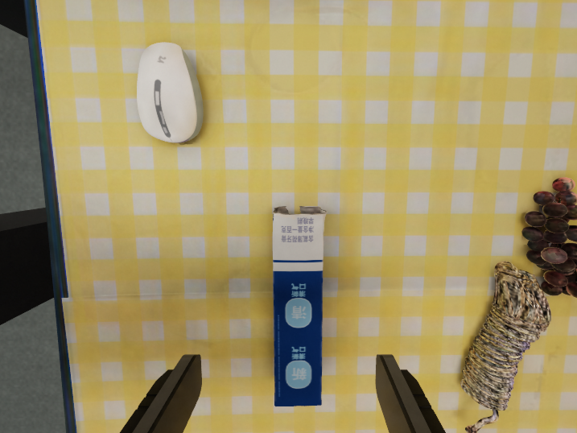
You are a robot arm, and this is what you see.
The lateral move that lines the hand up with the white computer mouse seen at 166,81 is one hundred twenty-eight millimetres to the left.
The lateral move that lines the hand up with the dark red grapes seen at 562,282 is three hundred fifteen millimetres to the right.
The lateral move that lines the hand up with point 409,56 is one hundred thirty-one millimetres to the right.
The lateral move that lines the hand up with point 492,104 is two hundred thirty-three millimetres to the right.
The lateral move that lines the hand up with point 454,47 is one hundred eighty-three millimetres to the right.
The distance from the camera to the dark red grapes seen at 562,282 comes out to two hundred forty millimetres.
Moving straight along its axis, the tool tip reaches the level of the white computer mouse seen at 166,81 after one hundred thirteen millimetres.
